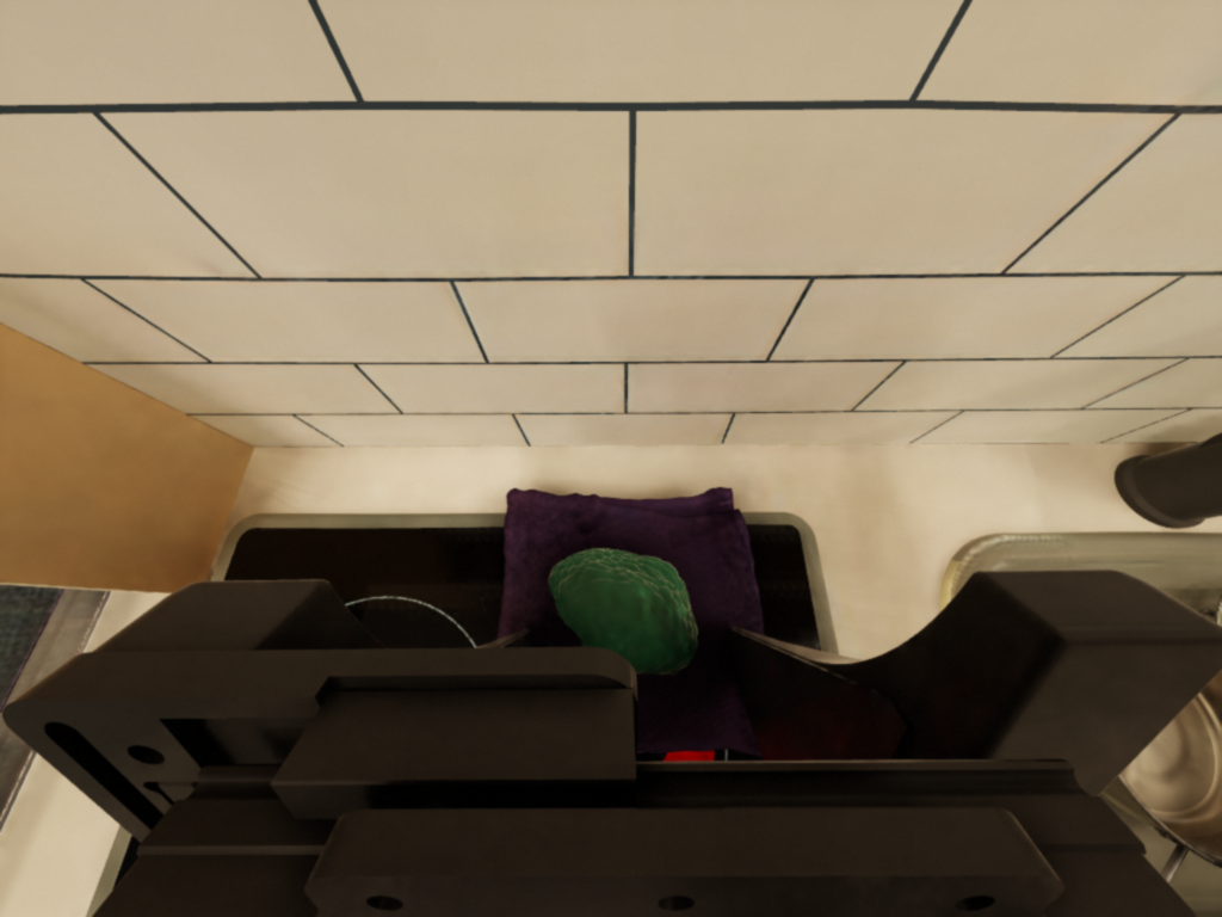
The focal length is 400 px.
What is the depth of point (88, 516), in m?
0.142
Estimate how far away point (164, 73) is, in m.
0.067
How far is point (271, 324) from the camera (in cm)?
12.3
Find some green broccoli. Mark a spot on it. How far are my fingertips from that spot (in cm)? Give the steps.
Where the fingertips would meet: pixel (630, 639), depth ≈ 15.3 cm
Green broccoli: pixel (627, 595), depth ≈ 11.7 cm
Forward = object depth - fingertip depth = 11.7 - 15.3 = -3.6 cm
Right of the fingertips ≈ -0.3 cm
Down from the fingertips ≈ -2.9 cm
Total distance = √(forward² + right² + down²) = √((-3.6)² + (-0.3)² + (-2.9)²) = 4.6 cm
